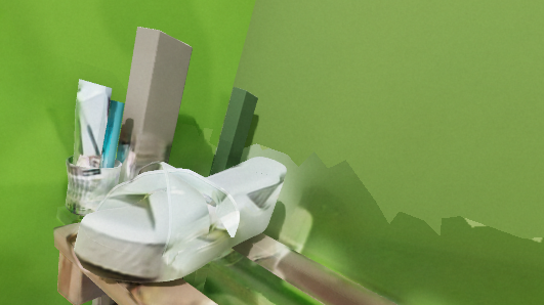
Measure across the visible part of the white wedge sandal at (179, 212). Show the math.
True span: about 8.9 cm
Endpoints: (178, 169), (183, 277)
Apparent span = sqrt((183 - 178)^2 + (277 - 169)^2) = 108 px
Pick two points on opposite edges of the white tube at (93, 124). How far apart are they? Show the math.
True span: about 3.1 cm
Endpoints: (74, 122), (106, 126)
Apparent span = sqrt((106 - 74)^2 + (126 - 122)^2) = 32 px
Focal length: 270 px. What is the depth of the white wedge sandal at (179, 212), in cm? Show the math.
Distance from the camera = focal length * true span / apparent span = 270 * 8.9 / 108 = 22.2 cm
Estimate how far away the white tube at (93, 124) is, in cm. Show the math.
Distance from the camera = focal length * true span / apparent span = 270 * 3.1 / 32 = 26.2 cm
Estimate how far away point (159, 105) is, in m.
0.295
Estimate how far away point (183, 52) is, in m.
0.294
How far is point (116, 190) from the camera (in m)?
0.233
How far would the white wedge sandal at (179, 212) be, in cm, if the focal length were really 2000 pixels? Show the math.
Distance from the camera = focal length * true span / apparent span = 2000 * 8.9 / 108 = 164.8 cm
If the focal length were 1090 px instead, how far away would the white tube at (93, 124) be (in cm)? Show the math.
Distance from the camera = focal length * true span / apparent span = 1090 * 3.1 / 32 = 105.6 cm
